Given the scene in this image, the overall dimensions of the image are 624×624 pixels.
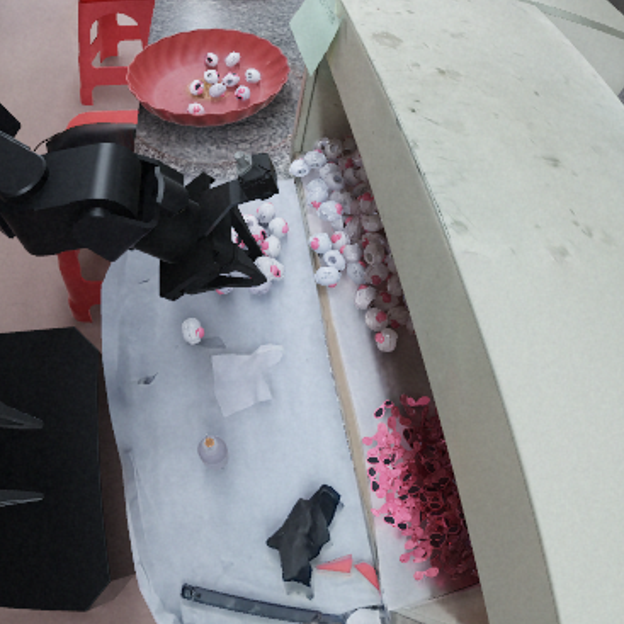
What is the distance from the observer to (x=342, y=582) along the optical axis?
1.262ft

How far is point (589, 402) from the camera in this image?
0.19 meters

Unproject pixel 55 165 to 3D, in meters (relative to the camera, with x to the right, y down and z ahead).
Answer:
(-0.193, -0.109, 0.300)

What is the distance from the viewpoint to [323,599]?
375mm

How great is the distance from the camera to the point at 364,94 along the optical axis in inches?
12.46

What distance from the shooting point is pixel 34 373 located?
0.89 m

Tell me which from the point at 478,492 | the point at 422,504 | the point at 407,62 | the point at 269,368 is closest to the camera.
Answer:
the point at 478,492

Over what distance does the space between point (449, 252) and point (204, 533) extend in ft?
1.10

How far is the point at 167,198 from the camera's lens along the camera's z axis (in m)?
0.33

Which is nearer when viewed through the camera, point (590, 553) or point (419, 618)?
point (590, 553)

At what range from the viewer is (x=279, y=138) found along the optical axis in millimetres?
639

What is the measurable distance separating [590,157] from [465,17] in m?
0.19

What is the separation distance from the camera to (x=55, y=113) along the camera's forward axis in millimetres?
1586

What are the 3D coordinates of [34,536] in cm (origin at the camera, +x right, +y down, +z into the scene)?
(-55.6, 44.0, 73.4)

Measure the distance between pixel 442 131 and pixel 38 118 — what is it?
190.3 centimetres

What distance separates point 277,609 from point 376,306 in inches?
12.92

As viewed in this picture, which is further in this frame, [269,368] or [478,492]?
[269,368]
